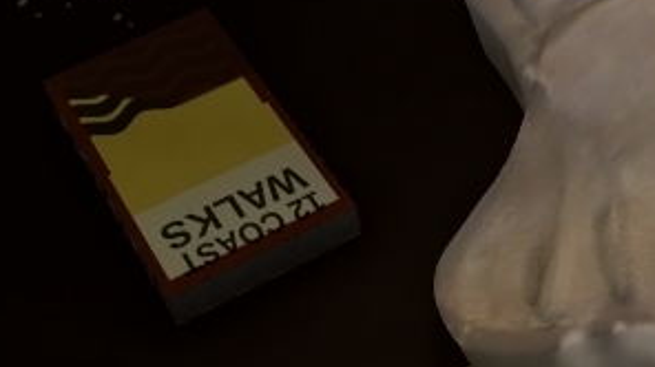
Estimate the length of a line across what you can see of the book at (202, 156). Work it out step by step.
Real size ≈ 10.3 cm
Opposite edges: (112, 209), (284, 110)
Apparent size = √((284 − 112)² + (209 − 110)²) = 198 px
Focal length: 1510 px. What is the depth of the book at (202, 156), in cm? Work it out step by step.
Distance from the camera = focal length × real size / apparent size = 1510 × 10.3 / 198 = 78.6 cm
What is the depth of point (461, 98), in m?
0.800
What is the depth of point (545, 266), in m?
0.659
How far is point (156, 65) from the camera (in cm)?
82.4
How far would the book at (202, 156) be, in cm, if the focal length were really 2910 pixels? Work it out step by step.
Distance from the camera = focal length × real size / apparent size = 2910 × 10.3 / 198 = 151.4 cm
